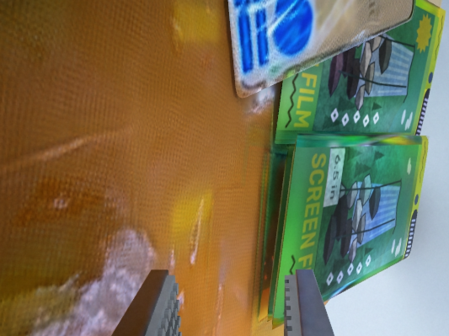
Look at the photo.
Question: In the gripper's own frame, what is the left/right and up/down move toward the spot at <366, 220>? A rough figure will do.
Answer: 7 cm right / 5 cm down

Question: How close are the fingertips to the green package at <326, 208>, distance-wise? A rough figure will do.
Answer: ~14 cm

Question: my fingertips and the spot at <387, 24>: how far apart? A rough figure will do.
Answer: ~22 cm

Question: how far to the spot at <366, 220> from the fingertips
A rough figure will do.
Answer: ~19 cm

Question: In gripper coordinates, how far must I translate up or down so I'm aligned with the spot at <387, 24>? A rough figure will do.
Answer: 7 cm up

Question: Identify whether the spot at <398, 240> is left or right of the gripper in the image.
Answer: Right

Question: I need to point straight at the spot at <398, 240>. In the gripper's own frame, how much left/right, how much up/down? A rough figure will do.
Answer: 10 cm right / 9 cm down

